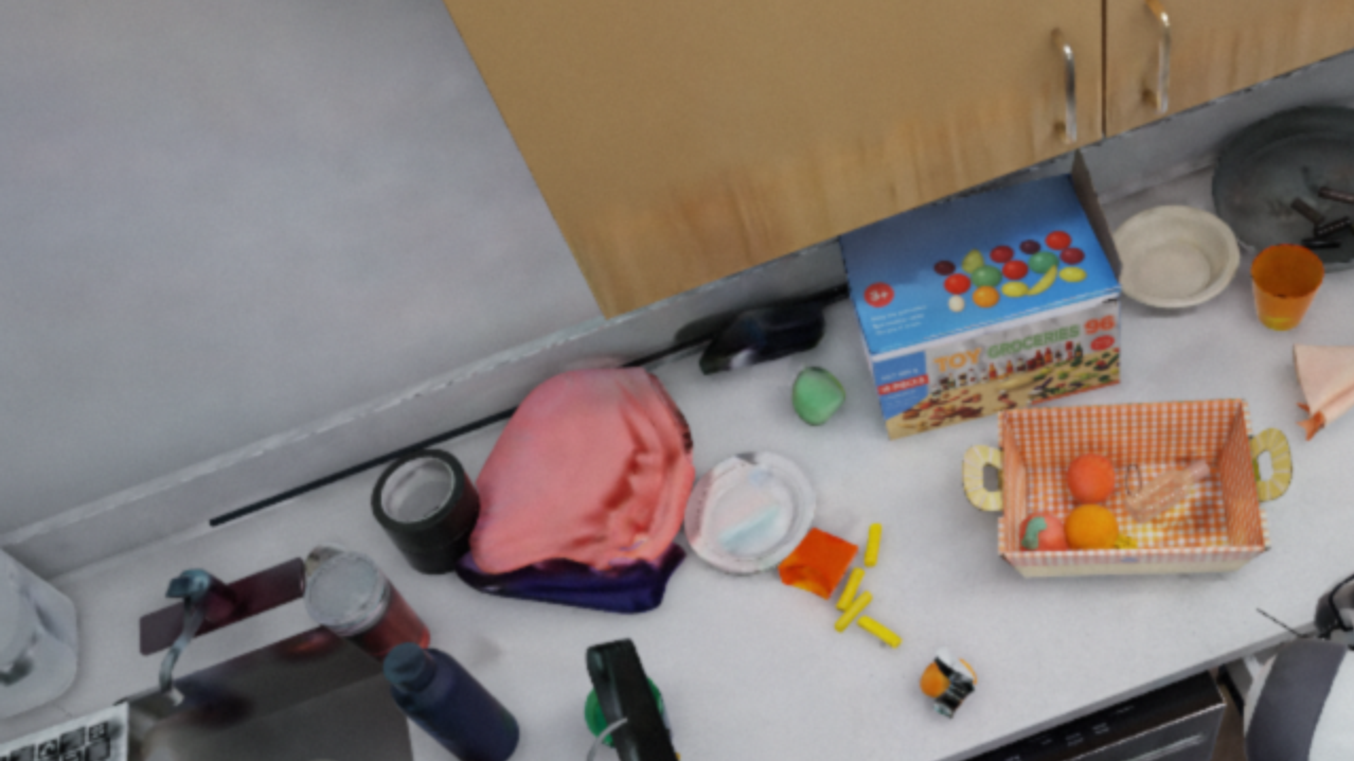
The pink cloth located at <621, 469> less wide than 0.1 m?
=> nope
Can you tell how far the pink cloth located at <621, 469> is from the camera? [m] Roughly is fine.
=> 1.7
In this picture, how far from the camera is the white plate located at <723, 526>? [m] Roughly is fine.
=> 1.6
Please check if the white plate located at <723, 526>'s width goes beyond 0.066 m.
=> yep
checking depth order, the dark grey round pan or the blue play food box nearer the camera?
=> blue play food box
